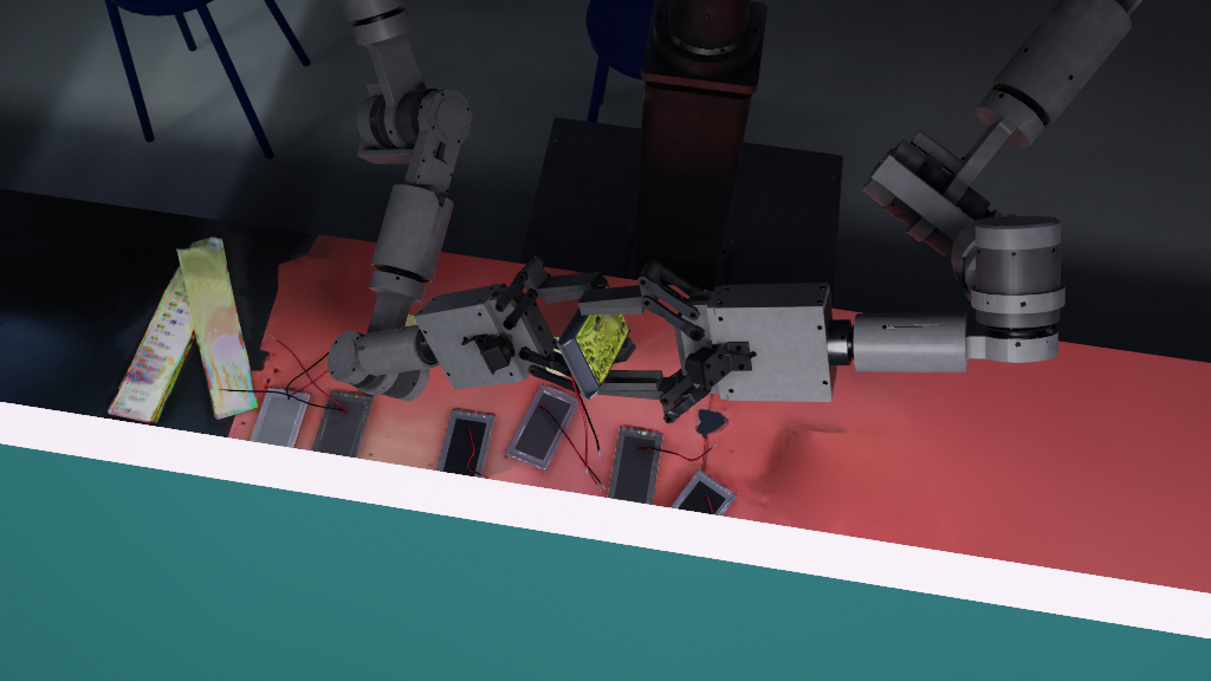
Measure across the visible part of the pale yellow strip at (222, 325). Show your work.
Physical size: about 5.9 cm
Edges: (195, 332), (239, 322)
Size in the image = sqrt((239 - 195)^2 + (332 - 322)^2) = 45 px
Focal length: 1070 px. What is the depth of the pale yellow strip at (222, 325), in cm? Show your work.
Distance from the camera = focal length * physical size / size in the image = 1070 * 5.9 / 45 = 140.3 cm
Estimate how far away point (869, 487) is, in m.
1.376
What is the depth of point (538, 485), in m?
1.373
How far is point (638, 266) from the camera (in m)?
1.752
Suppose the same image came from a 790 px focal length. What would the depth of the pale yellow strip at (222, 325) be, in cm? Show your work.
Distance from the camera = focal length * physical size / size in the image = 790 * 5.9 / 45 = 103.6 cm
